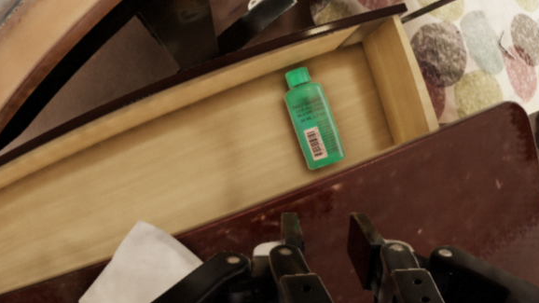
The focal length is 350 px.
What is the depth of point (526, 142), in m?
0.242
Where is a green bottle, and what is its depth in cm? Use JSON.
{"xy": [314, 125], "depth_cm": 33.1}
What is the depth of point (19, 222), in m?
0.320
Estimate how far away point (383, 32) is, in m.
0.305
